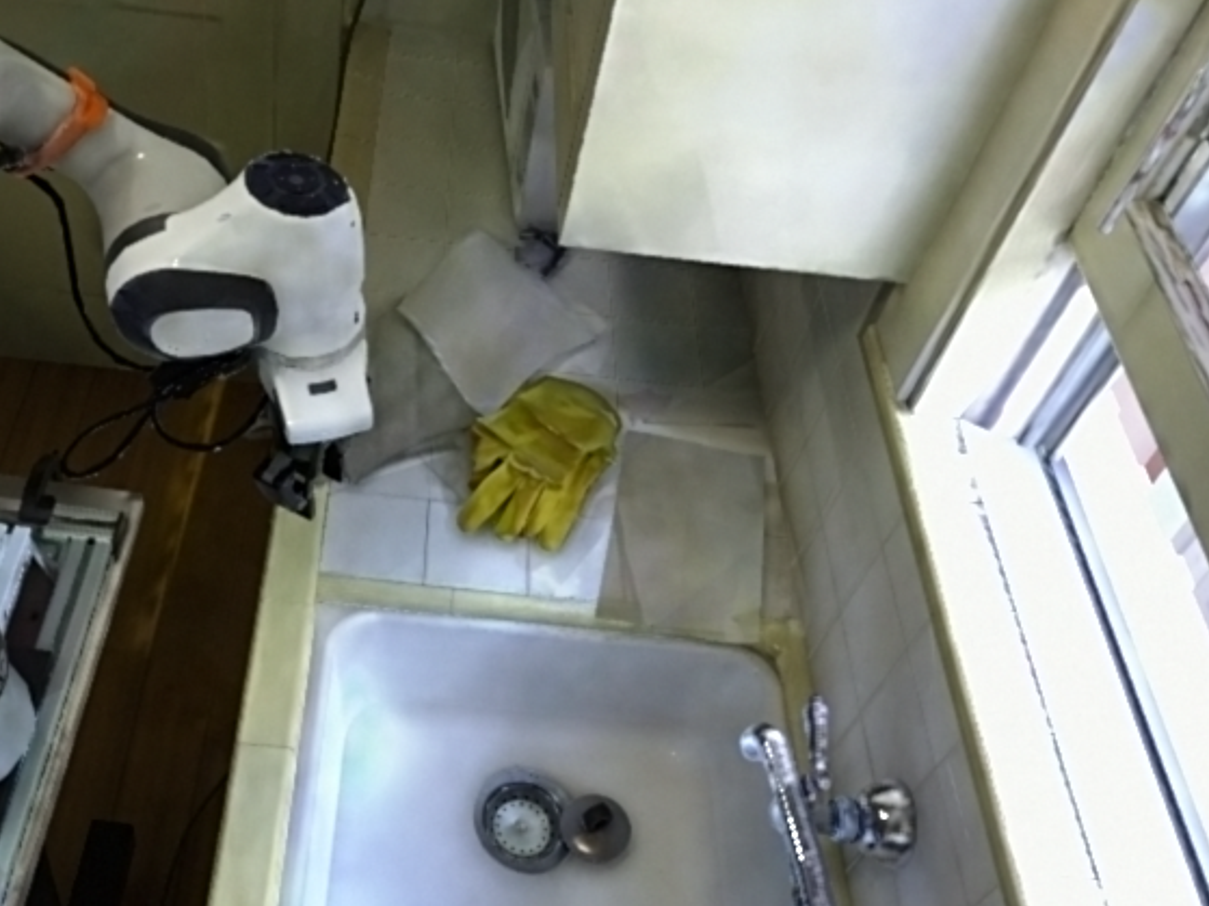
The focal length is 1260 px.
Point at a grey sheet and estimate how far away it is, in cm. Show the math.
Location: (712, 498)
Edges: (612, 525), (763, 551)
Apparent size = sqrt((763 - 612)^2 + (551 - 525)^2) = 153 px
True size: about 16.5 cm
Distance = focal length * true size / apparent size = 1260 * 16.5 / 153 = 135.9 cm
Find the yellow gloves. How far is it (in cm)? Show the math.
Location: (528, 491)
Edges: (471, 445), (600, 475)
Apparent size = sqrt((600 - 471)^2 + (475 - 445)^2) = 132 px
True size: about 14.7 cm
Distance = focal length * true size / apparent size = 1260 * 14.7 / 132 = 140.3 cm
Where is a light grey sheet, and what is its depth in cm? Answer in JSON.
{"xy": [489, 325], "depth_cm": 153.1}
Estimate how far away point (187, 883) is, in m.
1.98
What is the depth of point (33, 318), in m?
2.58
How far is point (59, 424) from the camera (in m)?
2.57
